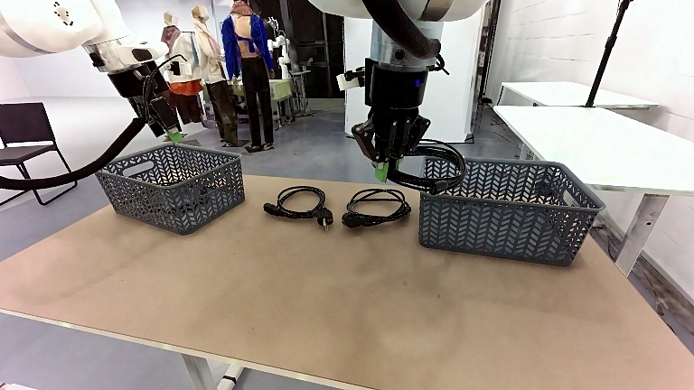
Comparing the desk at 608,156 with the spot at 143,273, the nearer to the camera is the spot at 143,273.
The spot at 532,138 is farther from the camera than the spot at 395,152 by 767 millimeters.
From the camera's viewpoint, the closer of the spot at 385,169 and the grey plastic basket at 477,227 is the spot at 385,169.
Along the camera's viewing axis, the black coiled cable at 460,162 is 508 millimeters out.
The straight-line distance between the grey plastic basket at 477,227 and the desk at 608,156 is 845 millimeters.
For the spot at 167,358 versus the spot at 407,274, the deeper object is the spot at 167,358.
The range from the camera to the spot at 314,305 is 487 millimeters.
